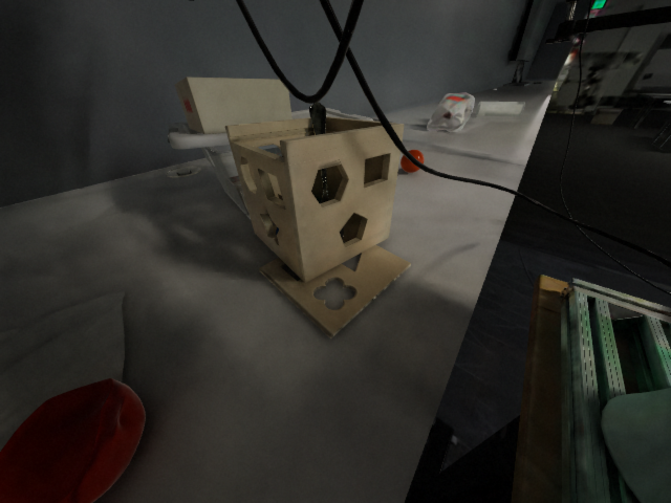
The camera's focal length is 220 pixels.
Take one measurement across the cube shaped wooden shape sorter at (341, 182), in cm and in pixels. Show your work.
Actual size ≈ 19.5 cm
Edge pixels: (247, 209), (398, 167)
Size in the image = √((398 − 247)² + (209 − 167)²) = 157 px
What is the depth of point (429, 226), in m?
0.34
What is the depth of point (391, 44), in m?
1.15
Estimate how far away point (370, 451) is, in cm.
13.9
